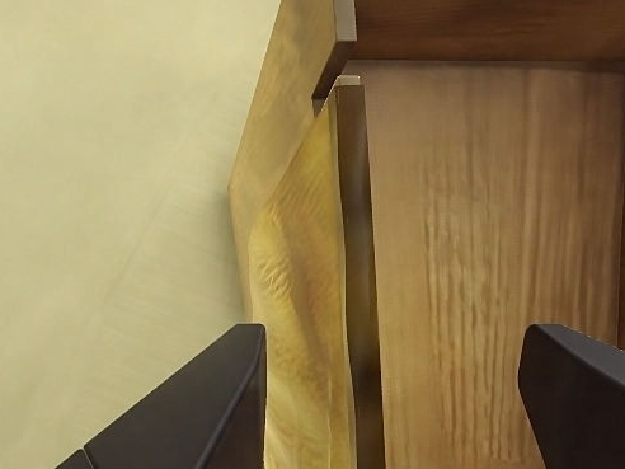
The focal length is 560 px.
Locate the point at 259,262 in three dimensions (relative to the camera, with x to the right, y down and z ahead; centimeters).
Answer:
(-1.4, 0.7, 14.5)

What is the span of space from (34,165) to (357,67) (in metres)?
0.11

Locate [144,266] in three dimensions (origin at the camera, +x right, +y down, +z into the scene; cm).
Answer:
(-5.5, 1.0, 18.2)

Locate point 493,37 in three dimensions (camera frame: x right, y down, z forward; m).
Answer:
(0.042, -0.045, 0.133)

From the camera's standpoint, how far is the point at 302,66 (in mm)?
101

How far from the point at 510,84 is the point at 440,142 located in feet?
0.08

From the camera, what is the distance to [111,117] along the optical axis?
0.19 metres

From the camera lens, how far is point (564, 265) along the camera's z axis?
0.16 meters

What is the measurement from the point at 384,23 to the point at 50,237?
0.12 m

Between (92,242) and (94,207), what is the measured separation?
12 millimetres

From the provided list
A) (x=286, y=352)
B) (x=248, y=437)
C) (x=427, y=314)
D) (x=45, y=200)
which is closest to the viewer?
(x=248, y=437)

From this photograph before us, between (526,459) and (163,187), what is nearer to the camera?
(526,459)

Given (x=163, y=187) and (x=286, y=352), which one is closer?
(x=286, y=352)

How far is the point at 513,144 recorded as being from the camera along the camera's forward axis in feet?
0.48

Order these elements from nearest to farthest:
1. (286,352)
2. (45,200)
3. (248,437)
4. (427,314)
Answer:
1. (248,437)
2. (286,352)
3. (427,314)
4. (45,200)

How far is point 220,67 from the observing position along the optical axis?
212 millimetres

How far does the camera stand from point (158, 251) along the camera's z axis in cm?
18.5

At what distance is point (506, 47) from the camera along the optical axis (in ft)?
0.45

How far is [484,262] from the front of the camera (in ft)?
0.49

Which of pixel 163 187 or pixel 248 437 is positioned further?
pixel 163 187

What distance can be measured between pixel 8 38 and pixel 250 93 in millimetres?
84

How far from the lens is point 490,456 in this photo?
0.511 ft

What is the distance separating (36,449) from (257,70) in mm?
149
